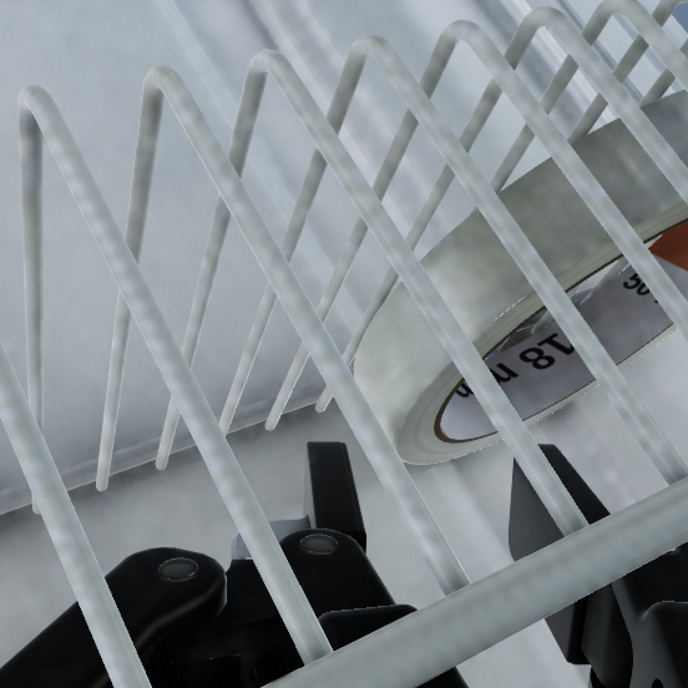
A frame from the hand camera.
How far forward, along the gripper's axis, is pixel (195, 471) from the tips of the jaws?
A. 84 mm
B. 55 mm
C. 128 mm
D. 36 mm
D
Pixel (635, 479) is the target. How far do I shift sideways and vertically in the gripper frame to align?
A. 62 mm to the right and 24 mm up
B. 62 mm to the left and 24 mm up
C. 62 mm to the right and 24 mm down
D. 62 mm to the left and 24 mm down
C
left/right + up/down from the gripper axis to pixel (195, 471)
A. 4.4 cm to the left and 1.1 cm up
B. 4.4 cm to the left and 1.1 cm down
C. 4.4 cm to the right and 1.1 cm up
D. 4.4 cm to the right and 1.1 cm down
B
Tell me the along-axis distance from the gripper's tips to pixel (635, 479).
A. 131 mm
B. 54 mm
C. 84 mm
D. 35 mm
B
